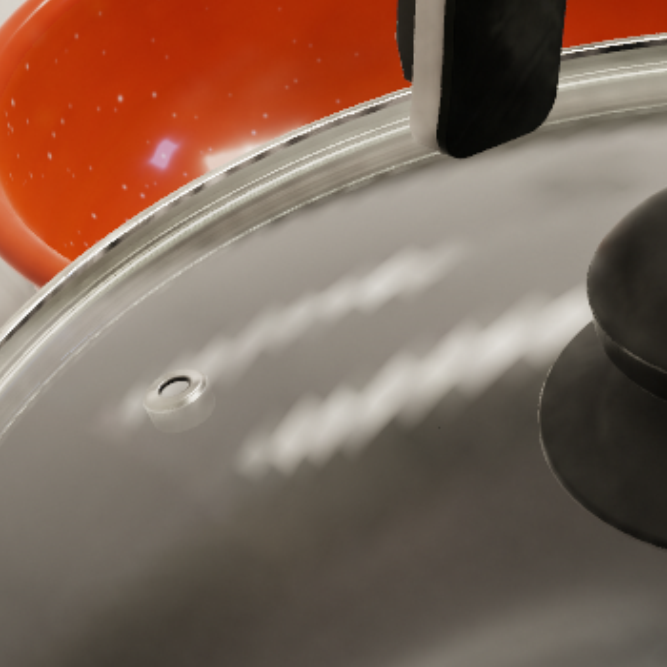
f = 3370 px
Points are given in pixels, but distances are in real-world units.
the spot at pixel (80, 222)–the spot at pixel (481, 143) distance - 25.9 centimeters.
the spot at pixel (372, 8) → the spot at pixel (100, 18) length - 6.1 centimeters.
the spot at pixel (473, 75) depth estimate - 42.0 centimeters.
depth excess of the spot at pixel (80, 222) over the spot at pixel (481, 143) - 24.9 centimeters.
